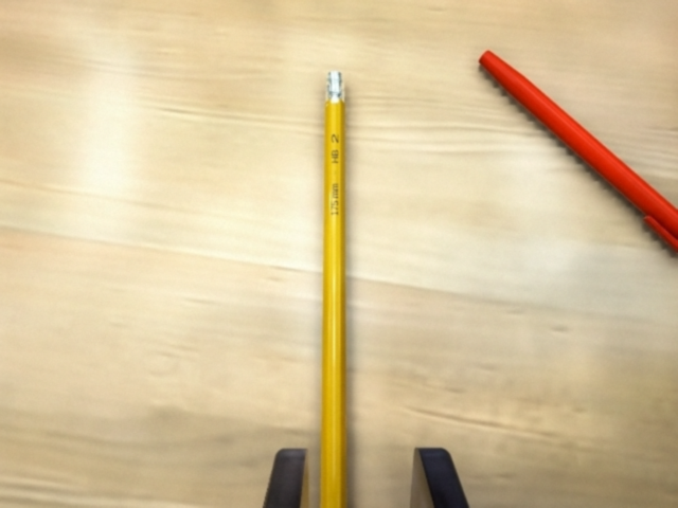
Prompt: Compute the depth of the yellow pencil seen at 336,131 in camera coordinates. Answer in cm. Digits only.
Response: 15.3

Prompt: Compute the depth of the red pen seen at 500,70 in camera coordinates. Answer in cm. Digits only.
Response: 16.3

Prompt: Compute the depth of pixel 488,375 in camera coordinates. Answer in cm. Digits only.
Response: 13.9

Prompt: Compute the depth of pixel 563,283 in camera coordinates. Answer in cm. Digits only.
Response: 14.8

Prompt: Compute the depth of pixel 358,389 in camera coordinates. Answer in cm. Digits only.
Response: 13.7

